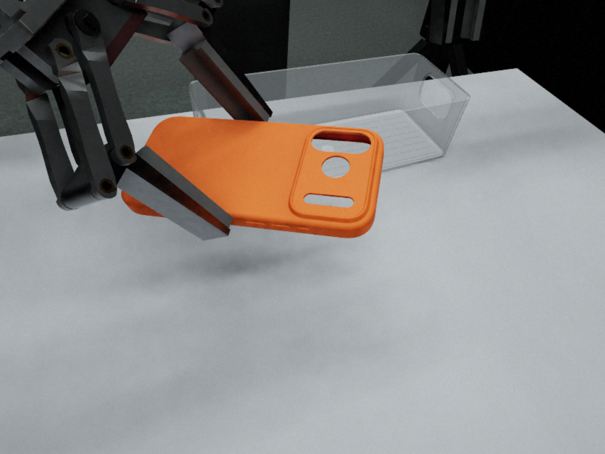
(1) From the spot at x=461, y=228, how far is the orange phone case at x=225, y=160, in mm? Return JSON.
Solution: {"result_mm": 238}
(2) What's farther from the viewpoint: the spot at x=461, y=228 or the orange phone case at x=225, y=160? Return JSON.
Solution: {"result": "spot at x=461, y=228"}
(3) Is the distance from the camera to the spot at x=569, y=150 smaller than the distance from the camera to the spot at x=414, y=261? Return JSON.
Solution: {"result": false}
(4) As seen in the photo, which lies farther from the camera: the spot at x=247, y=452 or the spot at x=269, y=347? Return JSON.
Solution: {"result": "spot at x=269, y=347"}
